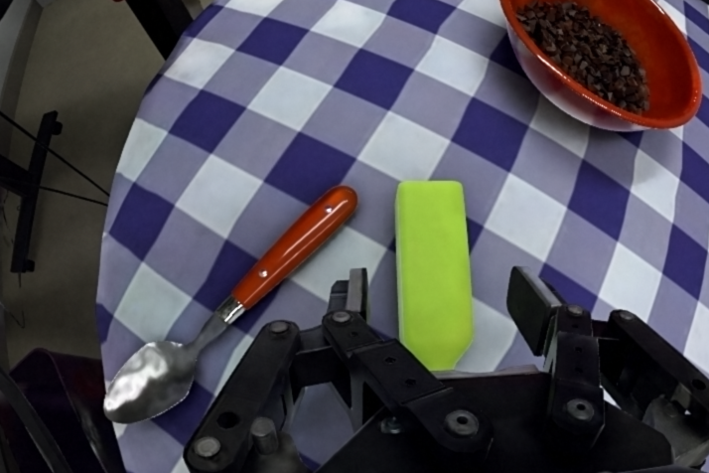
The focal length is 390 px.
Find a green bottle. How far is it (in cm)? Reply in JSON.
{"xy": [440, 300], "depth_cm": 17.7}
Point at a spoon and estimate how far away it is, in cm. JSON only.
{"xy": [126, 403], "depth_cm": 18.8}
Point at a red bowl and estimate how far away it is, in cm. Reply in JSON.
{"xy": [603, 0], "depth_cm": 22.6}
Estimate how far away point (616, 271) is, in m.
0.21
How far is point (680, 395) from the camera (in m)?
0.07
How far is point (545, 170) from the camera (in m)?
0.23
